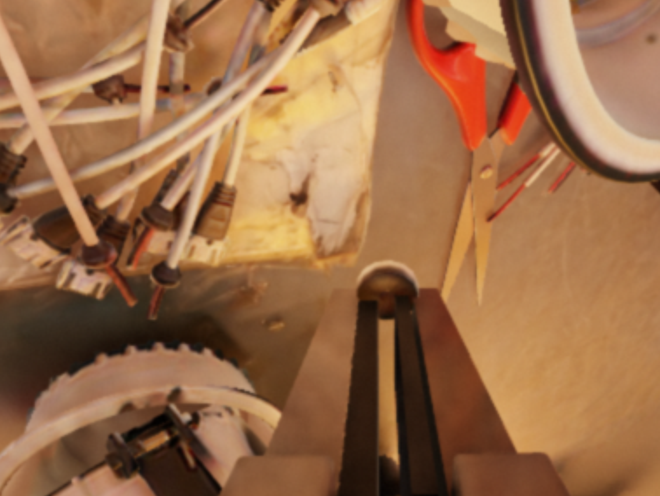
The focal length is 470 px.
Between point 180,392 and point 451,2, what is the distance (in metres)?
0.151

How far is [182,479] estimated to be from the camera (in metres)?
0.147

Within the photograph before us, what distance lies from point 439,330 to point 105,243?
13.2cm

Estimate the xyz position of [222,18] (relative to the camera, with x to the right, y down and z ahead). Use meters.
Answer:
(-0.030, -0.068, 0.154)

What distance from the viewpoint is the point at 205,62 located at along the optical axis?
15.9 cm

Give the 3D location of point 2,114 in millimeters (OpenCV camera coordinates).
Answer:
(-88, -35, 147)

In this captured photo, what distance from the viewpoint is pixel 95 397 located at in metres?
0.181

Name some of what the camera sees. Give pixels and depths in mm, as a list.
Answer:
- red handled scissors (470, 103): 193 mm

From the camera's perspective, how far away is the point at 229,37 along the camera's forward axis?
15.7 cm

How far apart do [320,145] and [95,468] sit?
13.3 centimetres

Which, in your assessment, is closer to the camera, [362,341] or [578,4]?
[362,341]

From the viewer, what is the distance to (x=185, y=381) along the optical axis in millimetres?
191

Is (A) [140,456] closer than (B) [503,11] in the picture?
No

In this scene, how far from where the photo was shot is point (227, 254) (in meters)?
0.199

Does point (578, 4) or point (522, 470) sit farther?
point (578, 4)

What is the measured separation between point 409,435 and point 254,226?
16.3cm

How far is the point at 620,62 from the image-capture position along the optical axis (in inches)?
3.95

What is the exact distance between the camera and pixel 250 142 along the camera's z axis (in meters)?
0.177
